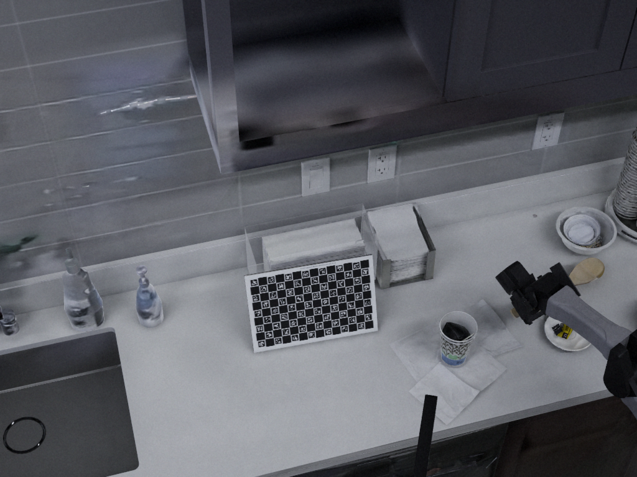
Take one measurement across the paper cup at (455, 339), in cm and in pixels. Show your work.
Actual span: about 7.9 cm
Edges: (440, 339), (473, 339)
Apparent span = 473 - 440 = 33 px
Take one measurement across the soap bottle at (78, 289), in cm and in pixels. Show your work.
Actual span: about 7.3 cm
Edges: (64, 296), (92, 283)
Apparent span = sqrt((92 - 64)^2 + (296 - 283)^2) = 31 px
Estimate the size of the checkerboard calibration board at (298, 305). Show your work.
Actual span: about 30.7 cm
Edges: (248, 314), (374, 293)
Apparent span = sqrt((374 - 248)^2 + (314 - 293)^2) = 128 px
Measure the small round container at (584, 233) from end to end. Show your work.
Actual span: about 9.1 cm
Edges: (563, 229), (599, 229)
Apparent span = 599 - 563 = 36 px
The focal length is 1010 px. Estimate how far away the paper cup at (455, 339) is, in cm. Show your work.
Distance from the camera = focal length * actual span / apparent span = 1010 * 7.9 / 33 = 241.8 cm
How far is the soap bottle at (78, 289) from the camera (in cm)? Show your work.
Distance from the camera = focal length * actual span / apparent span = 1010 * 7.3 / 31 = 237.8 cm
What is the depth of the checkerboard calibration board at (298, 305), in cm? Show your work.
Distance from the camera = focal length * actual span / apparent span = 1010 * 30.7 / 128 = 242.2 cm
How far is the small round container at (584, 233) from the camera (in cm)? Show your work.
Distance from the camera = focal length * actual span / apparent span = 1010 * 9.1 / 36 = 255.3 cm
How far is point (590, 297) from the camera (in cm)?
255.4
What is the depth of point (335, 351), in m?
2.441
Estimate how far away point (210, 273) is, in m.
2.600
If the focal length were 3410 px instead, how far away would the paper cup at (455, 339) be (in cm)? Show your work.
Distance from the camera = focal length * actual span / apparent span = 3410 * 7.9 / 33 = 816.3 cm
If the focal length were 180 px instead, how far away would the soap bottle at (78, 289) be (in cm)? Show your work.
Distance from the camera = focal length * actual span / apparent span = 180 * 7.3 / 31 = 42.4 cm
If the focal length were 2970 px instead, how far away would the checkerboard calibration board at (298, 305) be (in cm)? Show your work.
Distance from the camera = focal length * actual span / apparent span = 2970 * 30.7 / 128 = 712.3 cm
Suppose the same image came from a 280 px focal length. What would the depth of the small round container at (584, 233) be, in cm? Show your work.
Distance from the camera = focal length * actual span / apparent span = 280 * 9.1 / 36 = 70.8 cm
